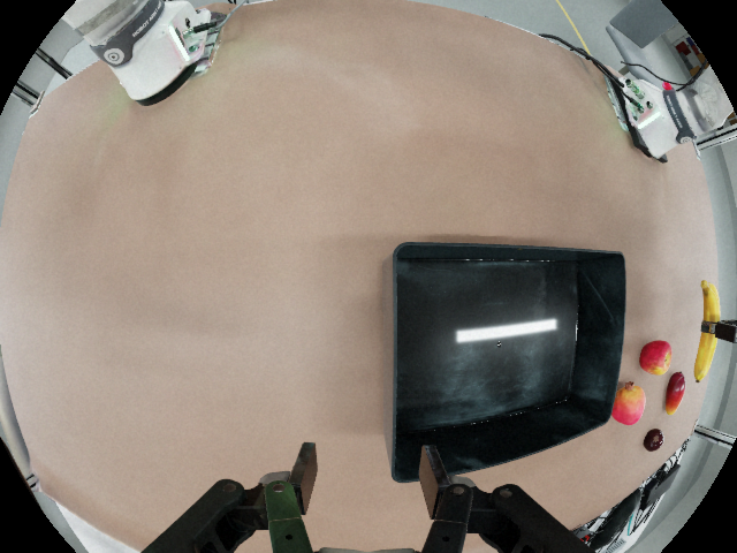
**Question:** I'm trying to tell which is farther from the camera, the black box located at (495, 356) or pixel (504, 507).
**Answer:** The black box located at (495, 356), I'd say.

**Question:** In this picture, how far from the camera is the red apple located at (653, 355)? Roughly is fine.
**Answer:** Close to 32 centimetres.

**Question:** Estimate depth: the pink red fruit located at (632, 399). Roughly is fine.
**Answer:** About 30 centimetres from the camera.

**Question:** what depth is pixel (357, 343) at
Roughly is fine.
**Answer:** It's about 32 centimetres away.

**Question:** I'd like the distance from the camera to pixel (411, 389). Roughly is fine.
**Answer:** It's roughly 32 centimetres from the lens.

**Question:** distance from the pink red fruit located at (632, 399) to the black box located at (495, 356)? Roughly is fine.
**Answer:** 33 centimetres

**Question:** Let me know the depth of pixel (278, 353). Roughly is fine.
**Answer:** Somewhere near 32 centimetres.

